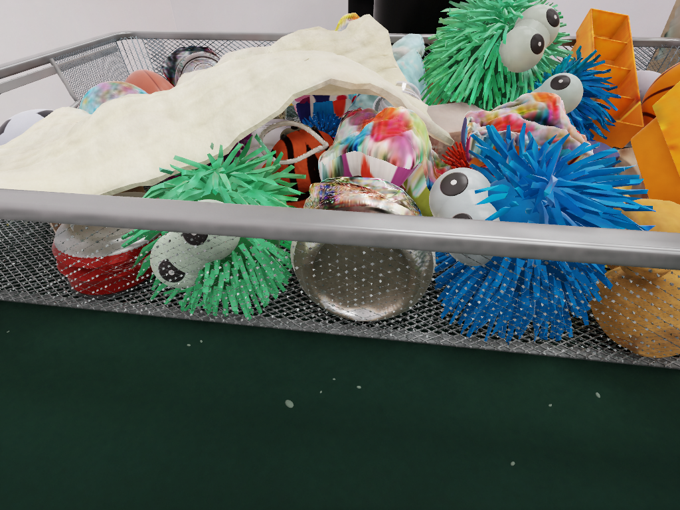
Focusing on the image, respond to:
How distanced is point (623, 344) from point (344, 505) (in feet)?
0.412

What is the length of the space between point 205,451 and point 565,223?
0.471ft

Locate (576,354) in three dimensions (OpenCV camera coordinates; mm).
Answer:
(100, 42, 168)

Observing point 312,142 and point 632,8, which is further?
point 632,8

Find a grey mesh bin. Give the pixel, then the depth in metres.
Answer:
(573,245), 0.108 metres

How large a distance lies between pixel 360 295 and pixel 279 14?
134.1 centimetres

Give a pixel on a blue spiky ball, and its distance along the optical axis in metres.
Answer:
(580, 94), 0.230 metres

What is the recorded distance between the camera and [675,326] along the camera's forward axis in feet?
0.468

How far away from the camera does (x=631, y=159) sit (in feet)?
0.883

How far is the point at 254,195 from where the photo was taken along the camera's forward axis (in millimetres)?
169

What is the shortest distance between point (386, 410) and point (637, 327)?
9.9 centimetres

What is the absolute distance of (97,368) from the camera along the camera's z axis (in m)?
0.167

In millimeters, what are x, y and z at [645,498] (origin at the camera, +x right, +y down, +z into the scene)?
(97, 77, 126)

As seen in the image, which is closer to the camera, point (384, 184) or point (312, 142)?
point (384, 184)

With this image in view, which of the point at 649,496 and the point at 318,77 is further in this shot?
the point at 318,77

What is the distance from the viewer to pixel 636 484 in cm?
12.9

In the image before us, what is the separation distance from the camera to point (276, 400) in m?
0.154

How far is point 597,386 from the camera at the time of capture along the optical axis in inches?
6.22

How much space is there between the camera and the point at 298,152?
0.663ft
